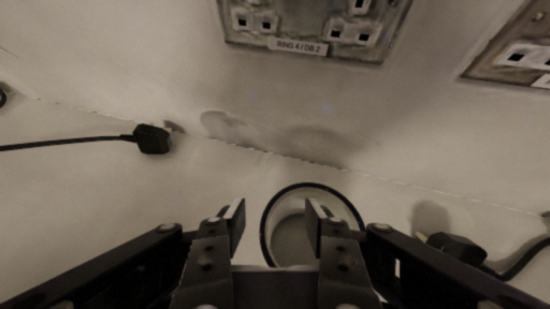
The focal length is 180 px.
**Question:** I'm the arm. In my wrist camera, how far is the black plug seen at (162, 144) above or below where I'm pointing?
**Answer:** 2 inches up.

**Question:** From the camera, how far is the black plug seen at (162, 144)?
**Answer:** 11 inches.

**Question:** Along the gripper's own up/down axis, how far is the spot at pixel (468, 54) from the gripper's pointing line?
**Answer:** 5 inches up.

**Question:** Vertical misalignment, gripper frame, to the spot at pixel (91, 59): how much and which way?
**Answer:** 6 inches up.

**Question:** How far are the pincers' tips from the spot at pixel (75, 230)?
**Answer:** 11 inches.

**Question:** How far forward, along the gripper's axis, is the spot at pixel (91, 59) from the tips of the jaws?
**Answer:** 5 inches.

**Question:** how far is the black plug seen at (162, 144) off the gripper centerline, left or right?
**Answer:** 7 inches to the left.

**Question:** Which way should the end effector shift to line up with the spot at pixel (468, 54), left or right?
**Answer:** Right.

